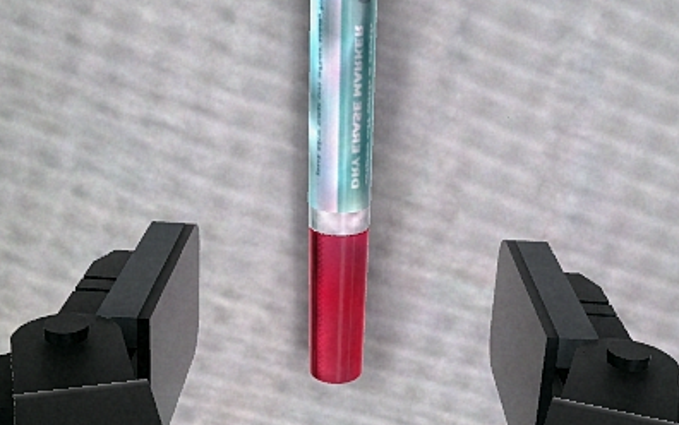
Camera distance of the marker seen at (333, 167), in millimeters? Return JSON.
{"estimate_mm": 250}
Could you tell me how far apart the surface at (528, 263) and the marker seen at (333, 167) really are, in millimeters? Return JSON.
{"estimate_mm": 110}
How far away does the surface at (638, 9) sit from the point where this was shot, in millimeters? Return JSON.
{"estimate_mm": 252}
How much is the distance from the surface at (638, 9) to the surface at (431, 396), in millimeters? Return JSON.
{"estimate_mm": 121}
